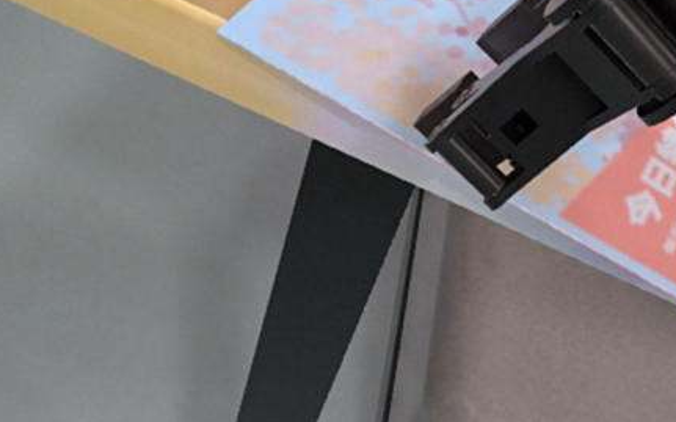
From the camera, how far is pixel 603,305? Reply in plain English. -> It's roughly 81.2 cm from the lens.
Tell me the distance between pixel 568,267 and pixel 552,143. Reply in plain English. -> 68.2 cm
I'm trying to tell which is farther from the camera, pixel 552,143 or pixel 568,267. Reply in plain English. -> Pixel 568,267 is more distant.
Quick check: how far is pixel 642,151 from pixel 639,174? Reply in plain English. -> Approximately 0.9 cm.
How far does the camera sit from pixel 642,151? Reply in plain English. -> Roughly 25.1 cm.
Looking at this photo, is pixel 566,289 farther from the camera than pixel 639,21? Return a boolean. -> true
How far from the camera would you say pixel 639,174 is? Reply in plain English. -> Roughly 24.6 cm from the viewpoint.
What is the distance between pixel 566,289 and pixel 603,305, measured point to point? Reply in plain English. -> About 3.4 cm, straight-line.
